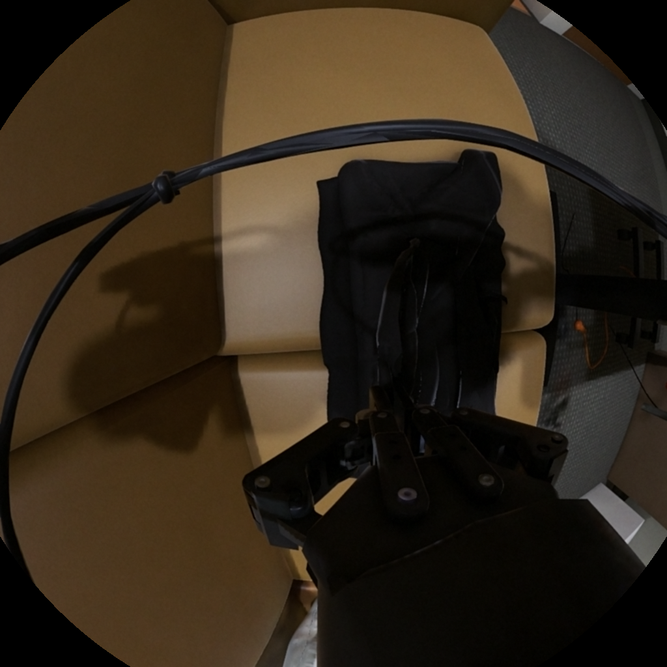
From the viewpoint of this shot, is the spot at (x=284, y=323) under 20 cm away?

no

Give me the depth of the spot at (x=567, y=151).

64.3 cm

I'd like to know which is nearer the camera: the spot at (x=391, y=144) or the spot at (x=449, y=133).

the spot at (x=449, y=133)

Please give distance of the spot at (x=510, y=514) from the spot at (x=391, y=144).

34.1 cm

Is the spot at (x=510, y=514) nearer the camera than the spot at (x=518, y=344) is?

yes

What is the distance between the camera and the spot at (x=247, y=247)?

29.1 cm

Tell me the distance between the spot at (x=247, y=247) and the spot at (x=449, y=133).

26.9 cm

